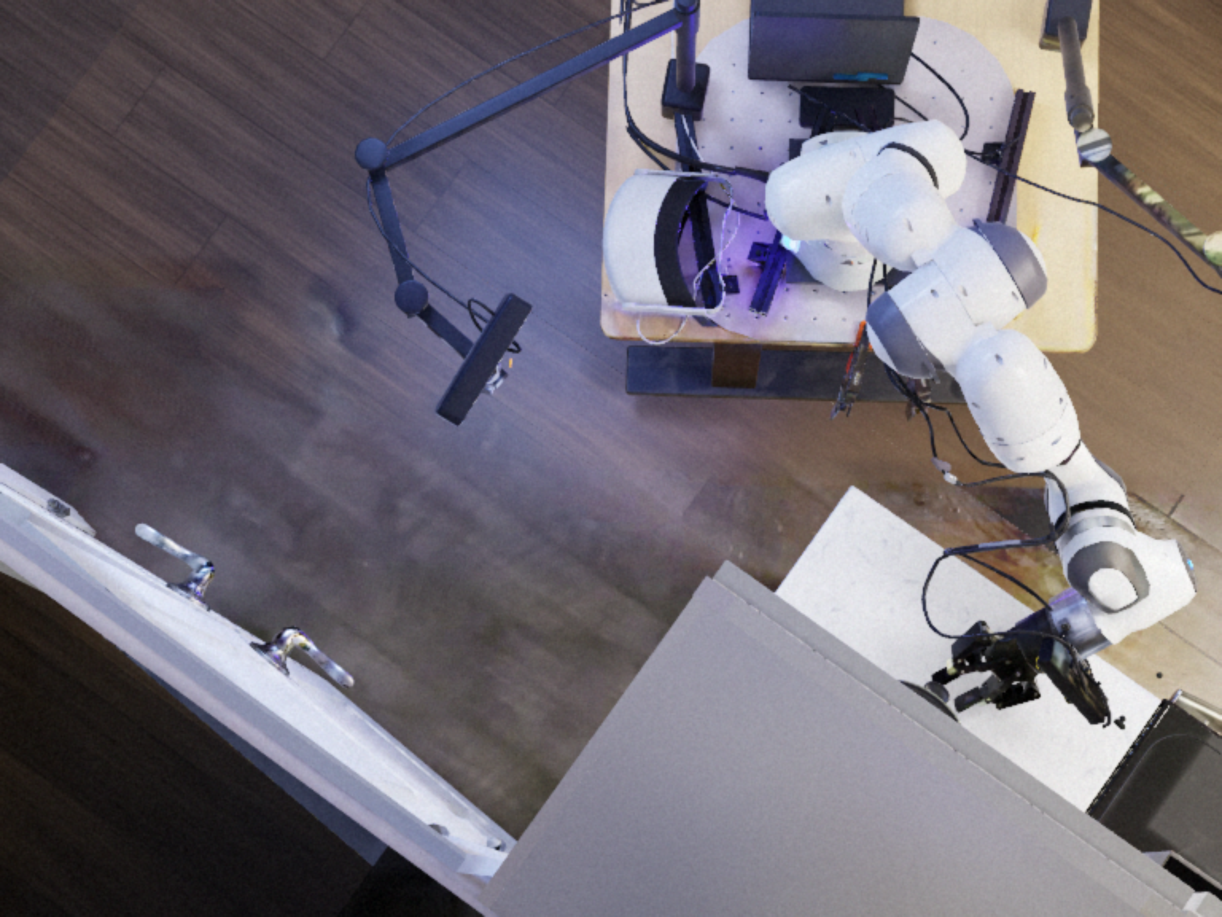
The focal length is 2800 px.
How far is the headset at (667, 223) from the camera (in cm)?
391.2
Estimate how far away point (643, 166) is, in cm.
390.9
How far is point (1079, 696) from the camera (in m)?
3.43
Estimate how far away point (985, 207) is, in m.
3.88
